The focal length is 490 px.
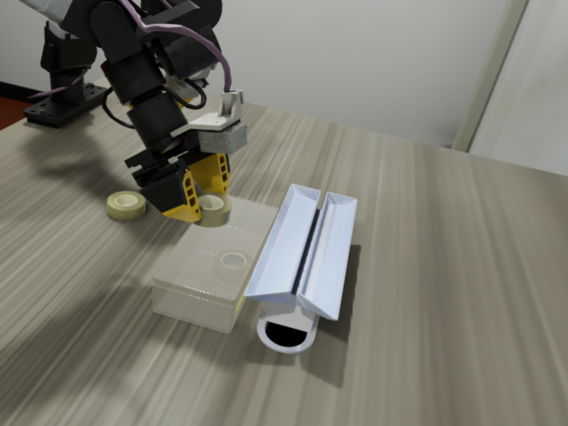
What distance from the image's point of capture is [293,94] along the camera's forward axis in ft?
7.910

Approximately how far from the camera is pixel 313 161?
3.251ft

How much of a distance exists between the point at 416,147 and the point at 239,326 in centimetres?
72.0

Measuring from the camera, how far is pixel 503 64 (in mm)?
2084

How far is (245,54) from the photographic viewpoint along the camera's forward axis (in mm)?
2362

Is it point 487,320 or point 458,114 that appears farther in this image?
point 458,114

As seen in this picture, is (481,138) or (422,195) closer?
(422,195)

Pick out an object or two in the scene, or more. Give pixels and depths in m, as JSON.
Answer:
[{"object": "olive tape roll", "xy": [217, 217], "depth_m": 0.575}, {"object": "pale yellow tape roll", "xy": [126, 202], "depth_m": 0.757}]

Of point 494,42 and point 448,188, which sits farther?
point 494,42

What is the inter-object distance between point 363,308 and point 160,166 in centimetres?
31.8

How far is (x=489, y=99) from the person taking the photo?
216.7 centimetres

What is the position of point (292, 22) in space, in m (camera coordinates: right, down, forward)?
(0.037, -0.871, 2.243)

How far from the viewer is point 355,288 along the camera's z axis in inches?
26.70

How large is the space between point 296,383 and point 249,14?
2.062m

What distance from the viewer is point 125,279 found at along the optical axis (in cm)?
62.2

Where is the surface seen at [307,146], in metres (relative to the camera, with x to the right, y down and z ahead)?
(0.050, -0.143, 1.050)

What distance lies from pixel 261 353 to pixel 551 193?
79.7 cm

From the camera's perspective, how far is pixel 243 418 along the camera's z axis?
0.484 m
